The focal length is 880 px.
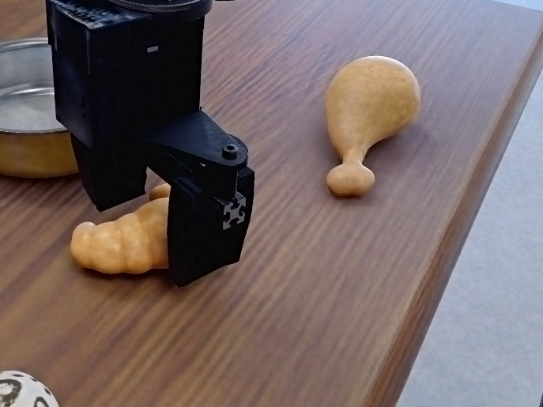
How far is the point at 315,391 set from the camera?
316 millimetres

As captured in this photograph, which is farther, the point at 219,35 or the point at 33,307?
the point at 219,35

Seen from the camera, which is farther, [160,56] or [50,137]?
[50,137]

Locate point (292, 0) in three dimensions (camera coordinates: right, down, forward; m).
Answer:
(0.014, -0.141, 0.608)

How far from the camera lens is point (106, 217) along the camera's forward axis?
393 millimetres

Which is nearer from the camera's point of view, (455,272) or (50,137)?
(50,137)

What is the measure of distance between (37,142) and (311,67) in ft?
0.62

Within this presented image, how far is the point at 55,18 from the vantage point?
0.959ft

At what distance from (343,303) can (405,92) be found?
0.13 meters

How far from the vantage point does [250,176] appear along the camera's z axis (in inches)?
12.75

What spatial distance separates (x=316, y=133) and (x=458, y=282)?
1069mm

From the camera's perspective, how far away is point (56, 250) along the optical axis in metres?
0.37

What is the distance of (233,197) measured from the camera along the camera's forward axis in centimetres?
31.4

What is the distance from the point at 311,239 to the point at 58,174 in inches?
4.89

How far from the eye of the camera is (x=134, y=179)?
380 millimetres

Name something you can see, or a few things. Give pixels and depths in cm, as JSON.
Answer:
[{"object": "chicken drumstick", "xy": [375, 100], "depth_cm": 43.4}]

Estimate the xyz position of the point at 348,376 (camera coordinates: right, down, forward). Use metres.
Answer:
(0.029, 0.064, 0.323)

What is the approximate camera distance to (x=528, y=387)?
1.29 meters
